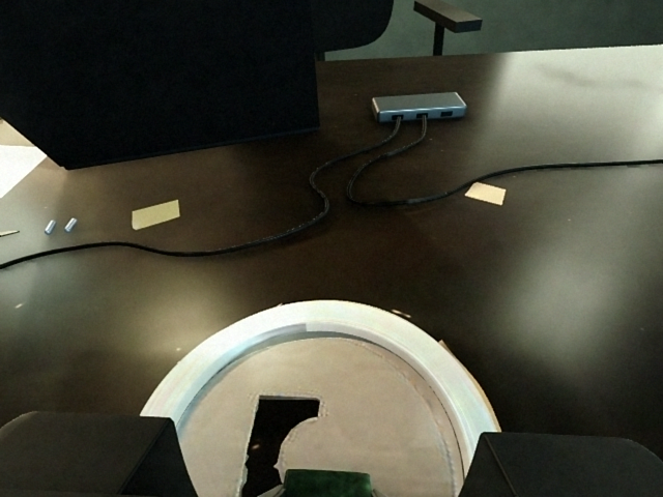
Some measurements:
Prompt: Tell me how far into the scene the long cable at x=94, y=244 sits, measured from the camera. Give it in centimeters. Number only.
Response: 33.9

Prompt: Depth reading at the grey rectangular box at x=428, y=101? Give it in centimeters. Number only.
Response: 49.6

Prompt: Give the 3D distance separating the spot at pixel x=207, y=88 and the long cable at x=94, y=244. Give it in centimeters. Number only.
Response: 17.5

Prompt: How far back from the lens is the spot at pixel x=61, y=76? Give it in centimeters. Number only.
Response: 33.1

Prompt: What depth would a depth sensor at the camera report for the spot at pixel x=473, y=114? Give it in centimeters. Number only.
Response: 50.5

